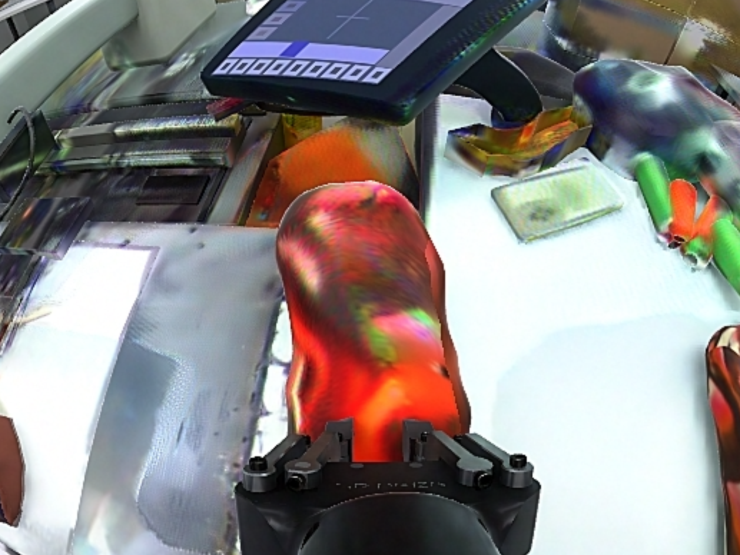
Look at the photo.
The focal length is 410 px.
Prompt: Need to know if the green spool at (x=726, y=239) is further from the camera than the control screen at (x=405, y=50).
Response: yes

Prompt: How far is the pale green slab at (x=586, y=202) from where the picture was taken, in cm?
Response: about 47.0 centimetres

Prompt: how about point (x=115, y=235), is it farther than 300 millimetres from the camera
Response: yes

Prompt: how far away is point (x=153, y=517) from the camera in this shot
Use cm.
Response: about 29.1 centimetres

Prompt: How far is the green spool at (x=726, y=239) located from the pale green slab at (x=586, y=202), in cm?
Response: about 21.1 centimetres

